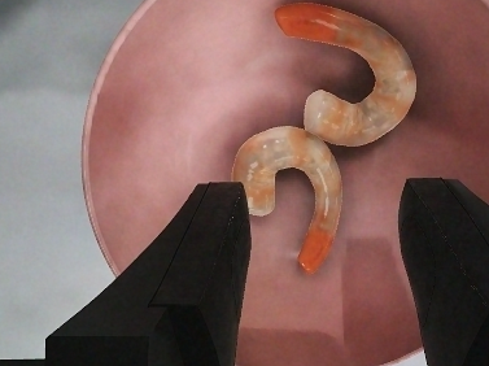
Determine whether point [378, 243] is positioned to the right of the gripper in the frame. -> Yep.
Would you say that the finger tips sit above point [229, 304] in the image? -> Yep.
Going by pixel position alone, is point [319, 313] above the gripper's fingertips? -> Nope.
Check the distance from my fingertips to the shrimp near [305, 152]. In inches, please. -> ~1.5 in.
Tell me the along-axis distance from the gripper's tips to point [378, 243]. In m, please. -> ~0.030 m.
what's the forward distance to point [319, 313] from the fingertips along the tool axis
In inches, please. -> ~0.3 in.
